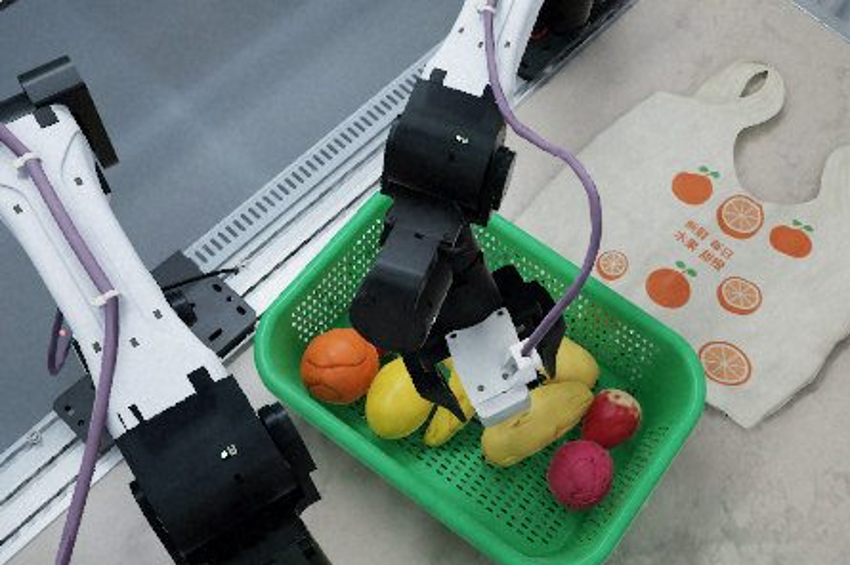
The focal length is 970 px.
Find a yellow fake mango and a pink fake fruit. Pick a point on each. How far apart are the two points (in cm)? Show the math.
Yellow fake mango: pixel (505, 438), depth: about 90.3 cm
Pink fake fruit: pixel (589, 481), depth: about 87.4 cm
Difference in the image plane: about 8.4 cm
Depth difference = 90.3 - 87.4 = 2.9 cm
Straight-line distance = sqrt(difference in the image plane^2 + depth difference^2) = sqrt(8.4^2 + 2.9^2) = 8.9 cm
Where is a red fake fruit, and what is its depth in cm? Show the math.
Pixel: (610, 407)
Edge pixels: (612, 389), (612, 448)
Apparent size = 448 - 389 = 59 px
Physical size: about 5.6 cm
Depth = focal length * physical size / apparent size = 970 * 5.6 / 59 = 92.1 cm
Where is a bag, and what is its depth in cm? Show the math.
Pixel: (692, 268)
Edge pixels: (638, 103), (846, 335)
Apparent size = sqrt((846 - 638)^2 + (335 - 103)^2) = 312 px
Physical size: about 34.9 cm
Depth = focal length * physical size / apparent size = 970 * 34.9 / 312 = 108.5 cm
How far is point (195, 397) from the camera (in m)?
0.486
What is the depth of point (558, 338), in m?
0.772
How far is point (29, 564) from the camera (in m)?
0.870
